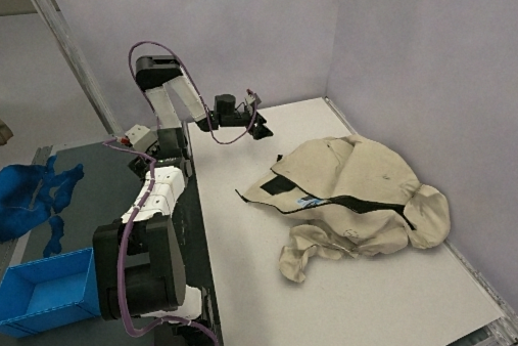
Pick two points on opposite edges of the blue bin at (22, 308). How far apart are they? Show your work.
Actual span ≈ 17.1 cm
Opposite edges: (31, 261), (47, 329)
Span in pixels = √((47 - 31)² + (329 - 261)²) = 70 px
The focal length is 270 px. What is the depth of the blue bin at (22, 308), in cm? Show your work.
Distance = focal length · actual span / span in pixels = 270 · 17.1 / 70 = 66.0 cm
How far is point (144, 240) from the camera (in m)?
0.376
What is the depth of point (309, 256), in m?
0.789
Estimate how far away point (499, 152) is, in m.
0.652
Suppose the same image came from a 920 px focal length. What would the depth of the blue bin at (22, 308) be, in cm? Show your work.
Distance = focal length · actual span / span in pixels = 920 · 17.1 / 70 = 224.7 cm
